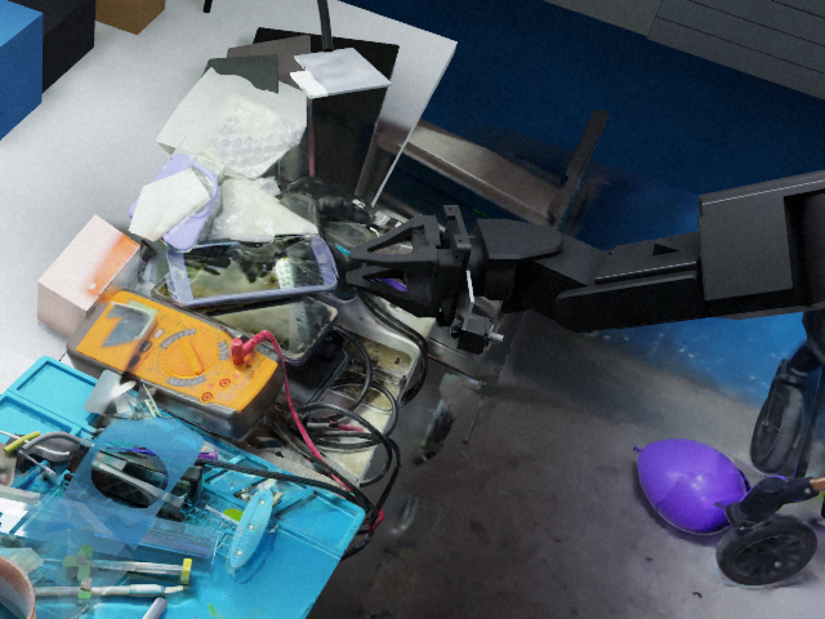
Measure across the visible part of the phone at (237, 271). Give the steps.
Physical size ≈ 14.3 cm
Edges: (172, 279), (328, 261)
Size in pixels = √((328 − 172)² + (279 − 261)²) = 157 px
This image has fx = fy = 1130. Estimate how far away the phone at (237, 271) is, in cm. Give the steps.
Depth = focal length × physical size ÷ size in pixels = 1130 × 14.3 ÷ 157 = 102.9 cm
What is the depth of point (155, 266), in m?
1.086
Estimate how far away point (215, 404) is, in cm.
91.5
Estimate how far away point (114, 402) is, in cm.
92.0
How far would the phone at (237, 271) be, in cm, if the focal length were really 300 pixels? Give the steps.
Depth = focal length × physical size ÷ size in pixels = 300 × 14.3 ÷ 157 = 27.3 cm
